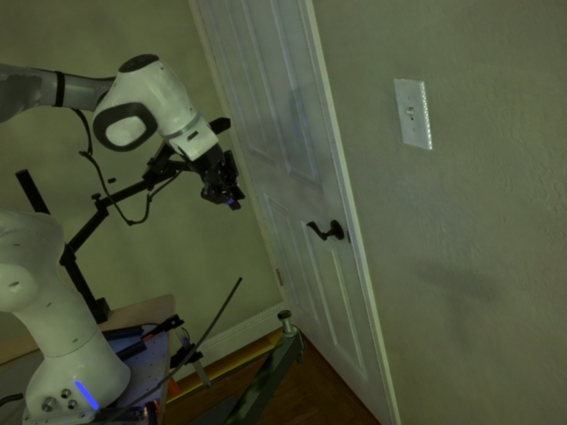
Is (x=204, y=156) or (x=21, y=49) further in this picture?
(x=21, y=49)

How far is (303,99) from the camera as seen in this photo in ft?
4.22

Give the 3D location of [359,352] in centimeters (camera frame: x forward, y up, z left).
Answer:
(173.3, -50.1, -27.1)

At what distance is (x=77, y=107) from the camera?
3.044 feet

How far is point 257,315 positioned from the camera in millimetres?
2420

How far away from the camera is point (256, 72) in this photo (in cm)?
151.6

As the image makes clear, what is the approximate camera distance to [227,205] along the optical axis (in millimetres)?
2170

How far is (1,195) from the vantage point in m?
1.78

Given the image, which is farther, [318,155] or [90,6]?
[90,6]

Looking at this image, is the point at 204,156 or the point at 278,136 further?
the point at 278,136

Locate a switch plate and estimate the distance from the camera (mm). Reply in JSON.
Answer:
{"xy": [411, 99], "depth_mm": 861}

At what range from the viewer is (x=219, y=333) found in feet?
7.75

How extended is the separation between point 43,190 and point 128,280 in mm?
513

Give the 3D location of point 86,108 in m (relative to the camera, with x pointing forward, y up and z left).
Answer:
(0.936, 0.201, 0.381)

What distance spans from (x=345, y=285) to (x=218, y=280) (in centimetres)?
87.6

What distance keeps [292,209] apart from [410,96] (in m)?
0.92

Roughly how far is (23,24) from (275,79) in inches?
36.69

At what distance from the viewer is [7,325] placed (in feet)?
6.34
